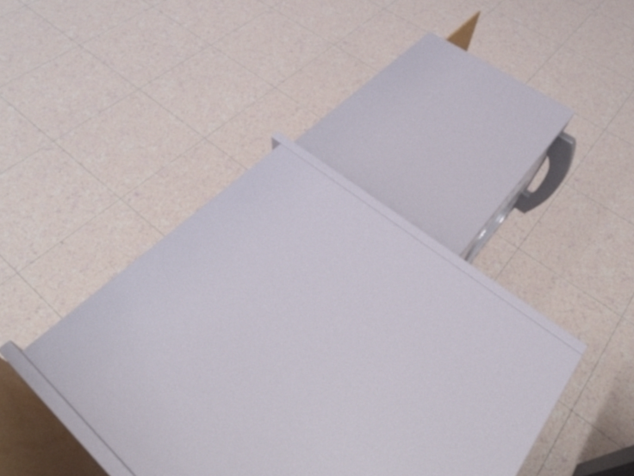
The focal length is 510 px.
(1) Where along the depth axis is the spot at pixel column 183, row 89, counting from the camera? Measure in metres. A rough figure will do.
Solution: 1.7 meters
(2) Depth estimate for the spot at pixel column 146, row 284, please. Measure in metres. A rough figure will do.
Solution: 0.4 meters
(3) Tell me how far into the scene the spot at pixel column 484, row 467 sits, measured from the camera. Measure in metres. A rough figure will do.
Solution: 0.3 meters
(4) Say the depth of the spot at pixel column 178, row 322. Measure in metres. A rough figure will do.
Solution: 0.4 meters
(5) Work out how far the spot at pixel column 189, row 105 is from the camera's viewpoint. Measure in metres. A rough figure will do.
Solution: 1.6 meters
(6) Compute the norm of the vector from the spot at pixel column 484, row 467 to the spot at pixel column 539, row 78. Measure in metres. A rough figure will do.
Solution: 1.8 meters
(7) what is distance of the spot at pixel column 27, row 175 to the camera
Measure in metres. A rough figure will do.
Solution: 1.5 meters
